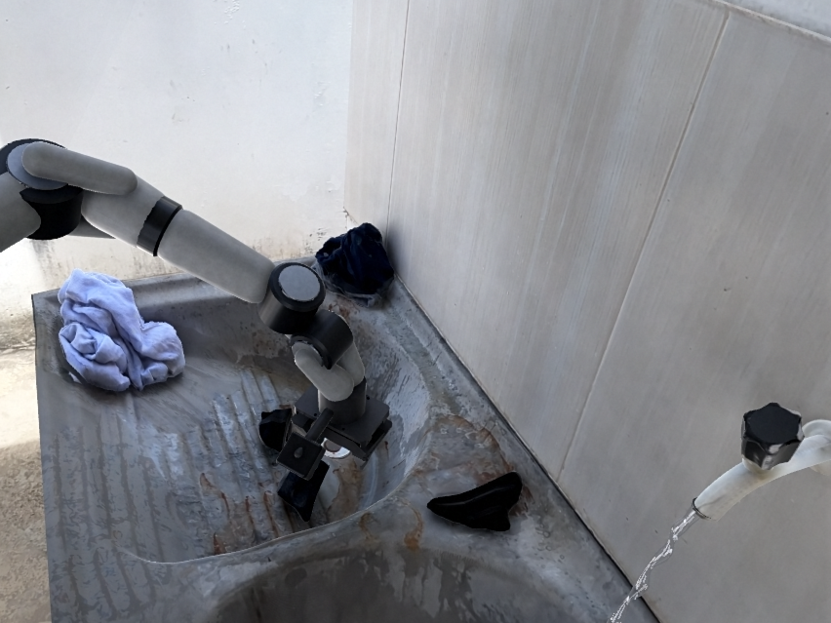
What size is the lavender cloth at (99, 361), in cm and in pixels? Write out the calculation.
True size ≈ 13.7 cm
Edges: (65, 326), (126, 388)
Apparent size = √((126 - 65)² + (388 - 326)²) = 87 px
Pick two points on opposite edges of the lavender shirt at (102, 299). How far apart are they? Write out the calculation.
True size ≈ 13.6 cm
Edges: (68, 278), (144, 325)
Apparent size = √((144 - 68)² + (325 - 278)²) = 89 px
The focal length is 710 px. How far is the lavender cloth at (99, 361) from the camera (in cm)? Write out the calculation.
Depth = focal length · true size / apparent size = 710 · 13.7 / 87 = 111.8 cm
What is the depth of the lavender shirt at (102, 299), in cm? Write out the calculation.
Depth = focal length · true size / apparent size = 710 · 13.6 / 89 = 108.5 cm
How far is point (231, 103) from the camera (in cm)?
239.7
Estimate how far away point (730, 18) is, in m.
0.53
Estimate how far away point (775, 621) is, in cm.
59.8
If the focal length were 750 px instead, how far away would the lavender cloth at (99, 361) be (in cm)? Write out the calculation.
Depth = focal length · true size / apparent size = 750 · 13.7 / 87 = 118.1 cm
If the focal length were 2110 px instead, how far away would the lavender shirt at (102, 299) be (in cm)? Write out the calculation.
Depth = focal length · true size / apparent size = 2110 · 13.6 / 89 = 322.4 cm
